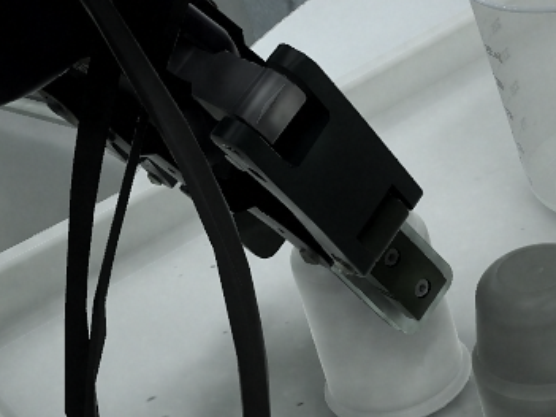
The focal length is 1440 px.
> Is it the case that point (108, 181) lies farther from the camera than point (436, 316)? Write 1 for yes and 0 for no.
1
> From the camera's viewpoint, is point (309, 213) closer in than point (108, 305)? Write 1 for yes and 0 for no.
1
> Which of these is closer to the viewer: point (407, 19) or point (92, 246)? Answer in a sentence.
For point (407, 19) versus point (92, 246), closer to the camera is point (92, 246).
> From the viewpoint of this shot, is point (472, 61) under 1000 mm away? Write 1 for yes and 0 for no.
1
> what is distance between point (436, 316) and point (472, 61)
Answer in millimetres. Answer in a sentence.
Point (436, 316) and point (472, 61) are 209 mm apart.
